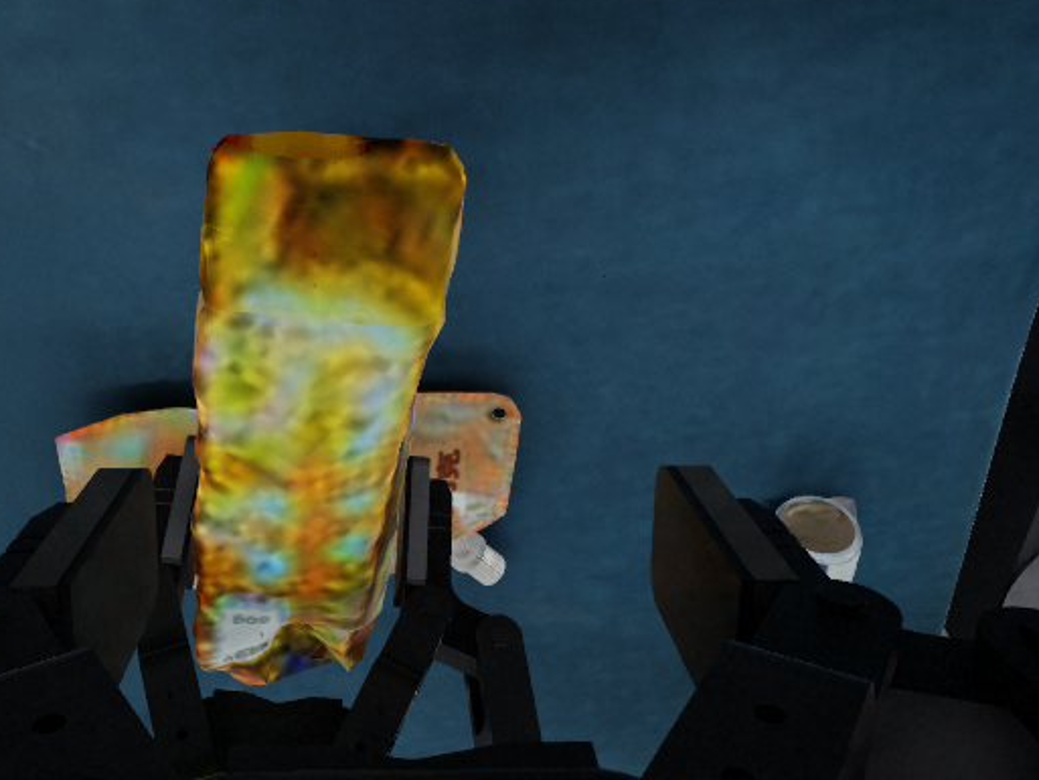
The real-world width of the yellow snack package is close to 5.1 cm.
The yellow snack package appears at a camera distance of 25.3 cm.
